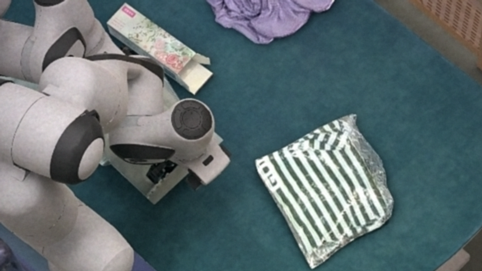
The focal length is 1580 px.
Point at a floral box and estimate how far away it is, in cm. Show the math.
Position in the image: (181, 56)
Endpoints: (115, 13), (207, 81)
Span in the image = √((207 − 115)² + (81 − 13)²) = 114 px
Physical span ≈ 22.8 cm
Distance = focal length × physical span ÷ span in the image = 1580 × 22.8 ÷ 114 = 316.0 cm
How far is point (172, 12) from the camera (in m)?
3.150
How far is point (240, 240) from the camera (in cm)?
295.8
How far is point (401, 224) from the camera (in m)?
2.949
